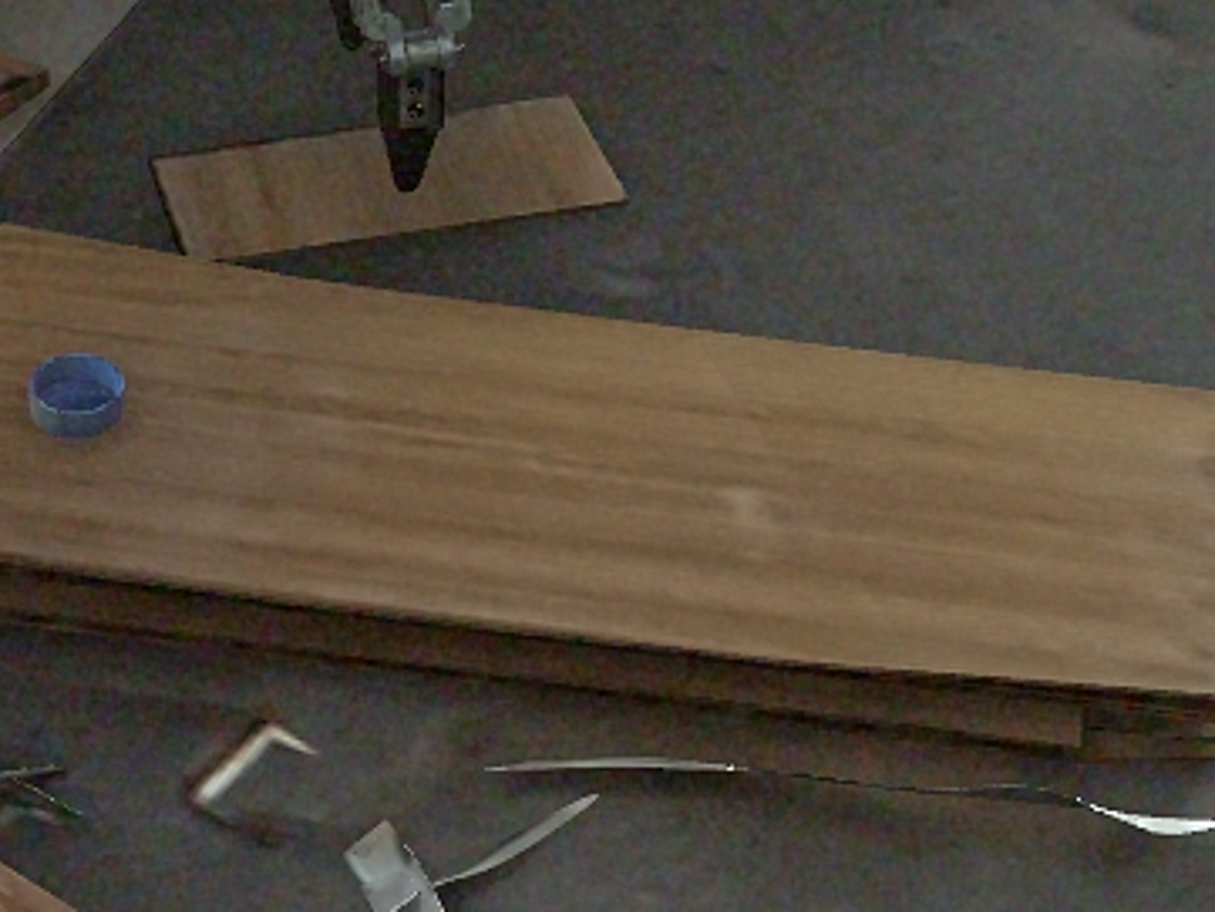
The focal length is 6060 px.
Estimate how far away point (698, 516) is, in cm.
192.4
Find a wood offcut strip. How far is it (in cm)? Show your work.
Position in the image: (294, 176)
Edges: (165, 214), (598, 150)
Size in pixels = sqrt((598 - 165)**2 + (214 - 150)**2) = 438 px
Actual size ~ 15.5 cm
Distance from the camera = focal length * actual size / size in pixels = 6060 * 15.5 / 438 = 214.5 cm
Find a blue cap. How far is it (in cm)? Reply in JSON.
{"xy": [99, 388], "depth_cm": 197.0}
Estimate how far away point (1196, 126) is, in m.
2.14
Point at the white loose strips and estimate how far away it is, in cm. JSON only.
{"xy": [398, 886], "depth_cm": 183.0}
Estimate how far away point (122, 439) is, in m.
1.95
